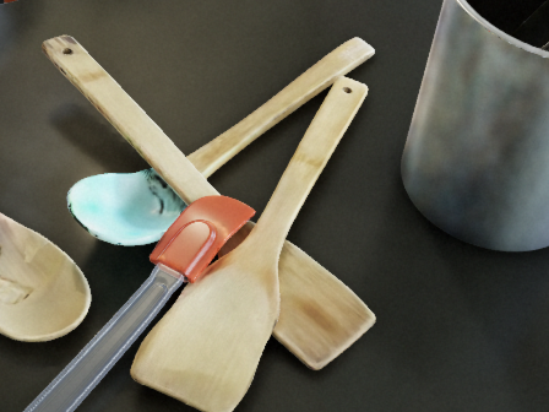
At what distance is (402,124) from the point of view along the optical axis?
590 millimetres

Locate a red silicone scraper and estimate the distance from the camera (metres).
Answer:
[216,217], 0.479 metres

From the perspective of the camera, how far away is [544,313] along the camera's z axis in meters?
0.484

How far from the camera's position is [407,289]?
486mm

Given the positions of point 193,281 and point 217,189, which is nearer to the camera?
point 193,281

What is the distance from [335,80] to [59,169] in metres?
0.219

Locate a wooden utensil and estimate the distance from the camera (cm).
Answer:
(340, 315), 46.2 cm

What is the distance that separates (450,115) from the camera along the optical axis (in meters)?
0.466

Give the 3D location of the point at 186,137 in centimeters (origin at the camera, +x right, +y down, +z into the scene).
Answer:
(-6.2, -4.8, 55.7)

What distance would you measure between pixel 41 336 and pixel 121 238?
0.224 feet

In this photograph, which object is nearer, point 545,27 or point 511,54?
point 511,54

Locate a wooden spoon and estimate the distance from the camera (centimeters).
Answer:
(23, 269), 46.1 centimeters

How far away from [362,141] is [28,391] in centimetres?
28.7

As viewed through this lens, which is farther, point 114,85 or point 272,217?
point 114,85

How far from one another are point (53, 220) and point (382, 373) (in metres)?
0.221

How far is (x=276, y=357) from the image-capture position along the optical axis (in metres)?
0.444

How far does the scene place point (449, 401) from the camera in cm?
43.6

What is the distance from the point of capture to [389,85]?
2.037 feet

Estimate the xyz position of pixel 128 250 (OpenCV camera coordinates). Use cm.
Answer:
(-8.9, 2.7, 48.4)

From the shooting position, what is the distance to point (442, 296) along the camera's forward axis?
485 mm
